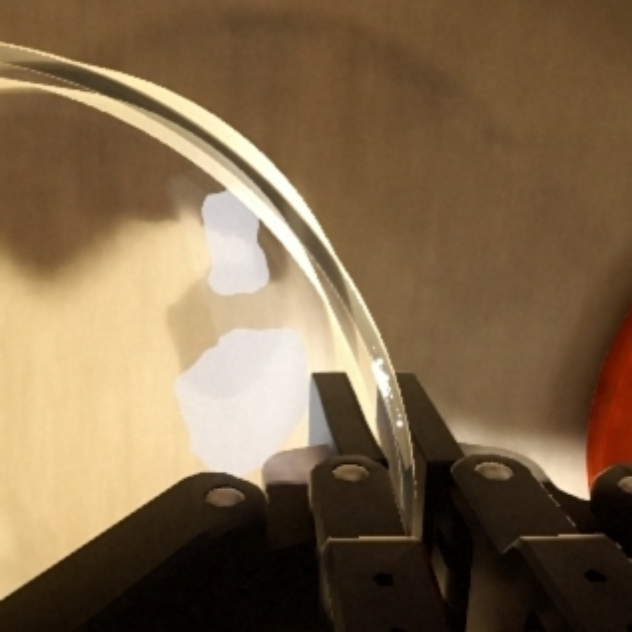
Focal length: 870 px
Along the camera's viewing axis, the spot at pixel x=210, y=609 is 11.8 cm out.
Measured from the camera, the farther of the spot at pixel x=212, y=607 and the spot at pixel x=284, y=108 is the spot at pixel x=284, y=108.
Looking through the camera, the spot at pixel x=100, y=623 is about 9.3 cm away.
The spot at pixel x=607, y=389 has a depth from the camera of 22.8 cm.
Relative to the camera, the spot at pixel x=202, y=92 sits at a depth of 20.8 cm.
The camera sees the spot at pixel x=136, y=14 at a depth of 20.2 cm.
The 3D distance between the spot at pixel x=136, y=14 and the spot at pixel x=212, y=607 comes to 14.2 cm.
